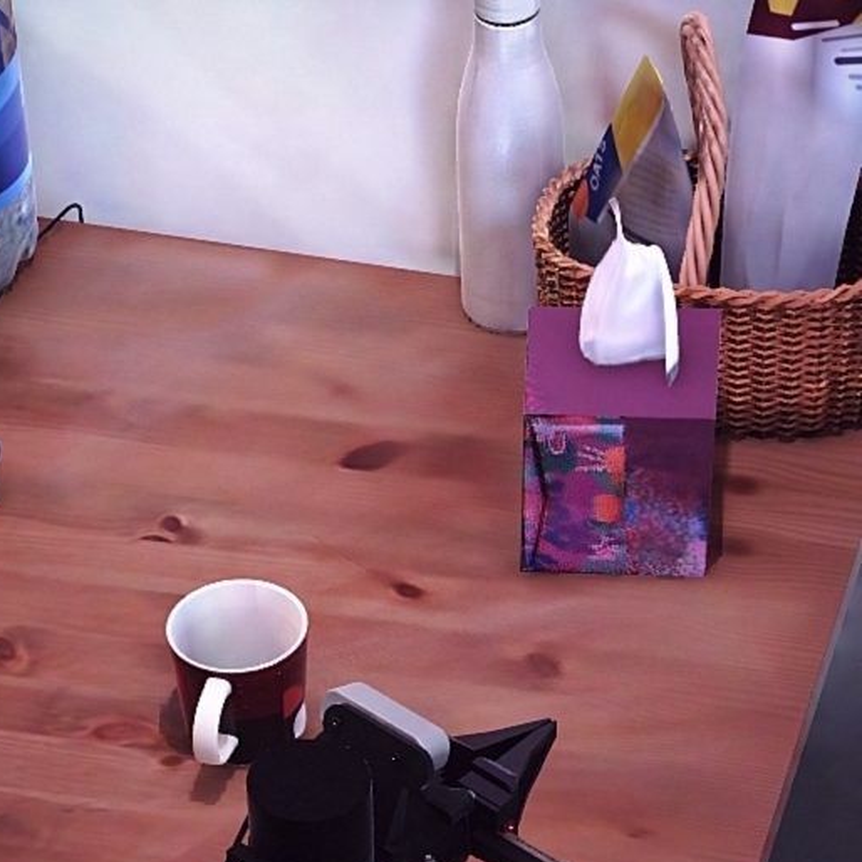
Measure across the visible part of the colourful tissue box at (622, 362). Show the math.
Real span ~ 20.9 cm
Edge pixels: (612, 573), (628, 241)
Apparent span = sqrt((628 - 612)**2 + (573 - 241)**2) = 332 px
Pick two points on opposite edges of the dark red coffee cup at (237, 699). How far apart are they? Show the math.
Real span ~ 10.7 cm
Edge pixels: (237, 580), (237, 764)
Apparent span = 764 - 580 = 184 px
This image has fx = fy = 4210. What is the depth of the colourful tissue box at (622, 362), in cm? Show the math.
Distance from the camera = focal length * real span / apparent span = 4210 * 20.9 / 332 = 265.0 cm
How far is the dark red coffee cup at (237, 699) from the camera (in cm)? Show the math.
Distance from the camera = focal length * real span / apparent span = 4210 * 10.7 / 184 = 244.8 cm
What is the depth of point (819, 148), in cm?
260.8
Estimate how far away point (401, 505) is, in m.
2.628
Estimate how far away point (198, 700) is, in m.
2.421
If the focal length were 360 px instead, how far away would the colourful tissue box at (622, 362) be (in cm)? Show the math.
Distance from the camera = focal length * real span / apparent span = 360 * 20.9 / 332 = 22.7 cm
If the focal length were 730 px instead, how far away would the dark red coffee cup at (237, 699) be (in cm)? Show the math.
Distance from the camera = focal length * real span / apparent span = 730 * 10.7 / 184 = 42.5 cm
